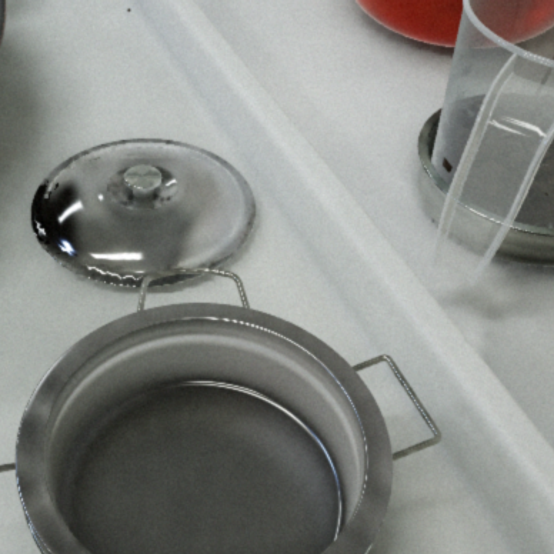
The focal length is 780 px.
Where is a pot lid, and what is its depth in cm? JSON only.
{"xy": [129, 232], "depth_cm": 30.1}
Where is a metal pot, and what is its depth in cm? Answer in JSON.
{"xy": [260, 426], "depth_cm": 24.2}
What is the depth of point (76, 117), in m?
0.370
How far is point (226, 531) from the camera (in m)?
0.219
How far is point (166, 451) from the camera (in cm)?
23.6
